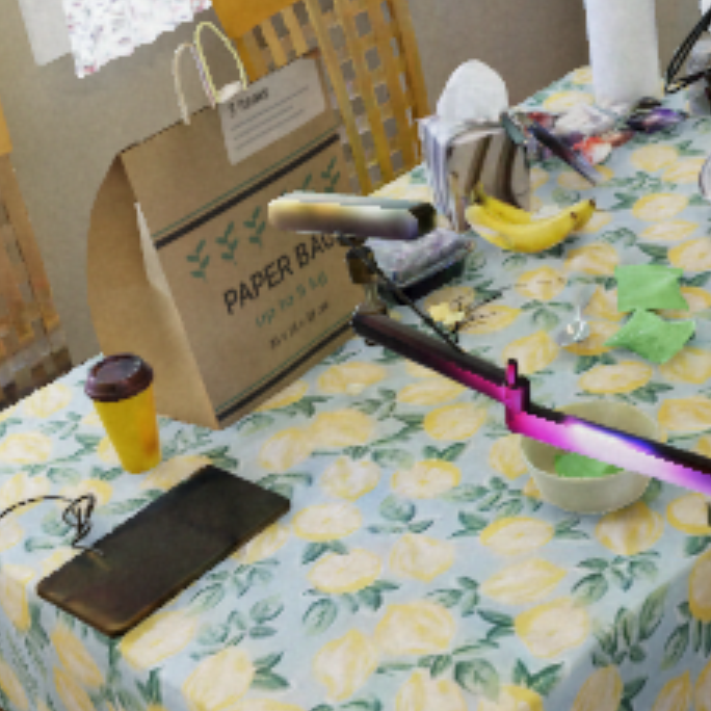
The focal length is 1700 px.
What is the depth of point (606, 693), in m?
1.62
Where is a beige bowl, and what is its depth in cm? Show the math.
Location: (609, 500)
Edge pixels: (527, 467), (632, 501)
Size in the image = sqrt((632 - 527)**2 + (501 - 467)**2) = 110 px
Real size ~ 11.3 cm
Distance = focal length * real size / size in the image = 1700 * 11.3 / 110 = 174.6 cm
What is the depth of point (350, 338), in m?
2.18
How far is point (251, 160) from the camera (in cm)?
200.4
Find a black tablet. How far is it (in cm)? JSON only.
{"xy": [204, 497], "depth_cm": 193.0}
